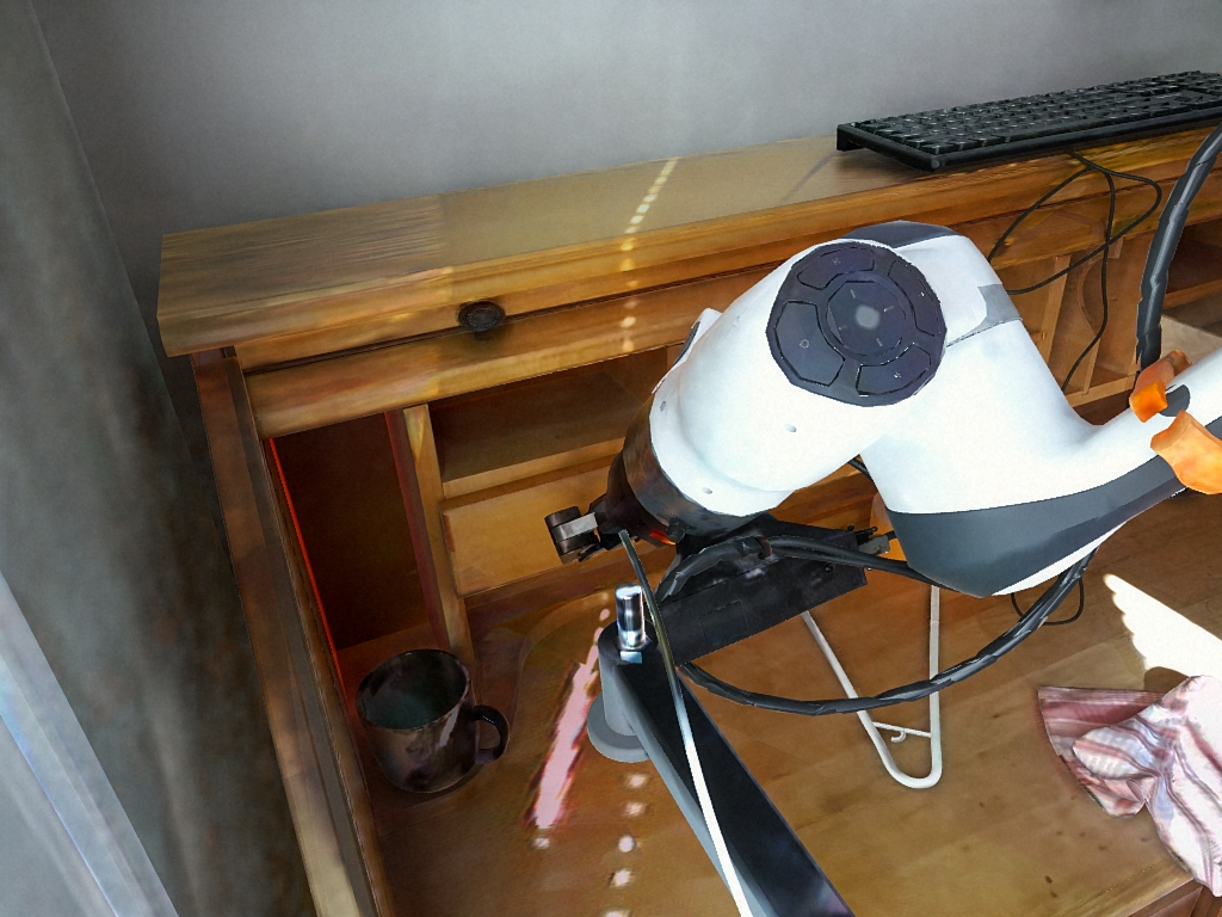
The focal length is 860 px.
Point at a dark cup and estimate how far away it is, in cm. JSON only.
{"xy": [425, 748], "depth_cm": 64.3}
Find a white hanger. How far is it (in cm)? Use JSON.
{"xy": [914, 782], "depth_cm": 67.6}
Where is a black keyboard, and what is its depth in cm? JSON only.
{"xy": [943, 145], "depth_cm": 68.4}
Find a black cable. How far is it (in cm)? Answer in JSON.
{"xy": [994, 250], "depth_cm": 68.8}
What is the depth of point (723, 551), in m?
0.45
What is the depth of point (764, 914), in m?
0.21
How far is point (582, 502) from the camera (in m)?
0.68
